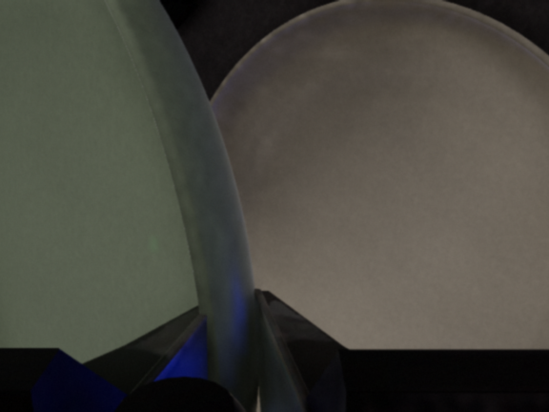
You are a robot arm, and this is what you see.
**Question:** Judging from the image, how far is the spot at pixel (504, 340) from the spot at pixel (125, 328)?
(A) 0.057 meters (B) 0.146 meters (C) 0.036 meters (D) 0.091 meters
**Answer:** (B)

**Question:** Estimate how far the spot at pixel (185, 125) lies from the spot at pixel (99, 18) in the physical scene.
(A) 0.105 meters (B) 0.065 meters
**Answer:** (B)

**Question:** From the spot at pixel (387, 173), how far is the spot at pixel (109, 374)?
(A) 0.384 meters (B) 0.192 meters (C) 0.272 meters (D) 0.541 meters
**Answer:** (B)

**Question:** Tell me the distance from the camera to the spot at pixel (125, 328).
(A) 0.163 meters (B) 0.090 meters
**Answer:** (A)

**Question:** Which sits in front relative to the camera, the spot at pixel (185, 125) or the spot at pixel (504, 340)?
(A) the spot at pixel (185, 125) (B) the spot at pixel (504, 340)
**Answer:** (A)

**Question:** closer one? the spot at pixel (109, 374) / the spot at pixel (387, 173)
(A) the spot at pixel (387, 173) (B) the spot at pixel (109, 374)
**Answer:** (B)

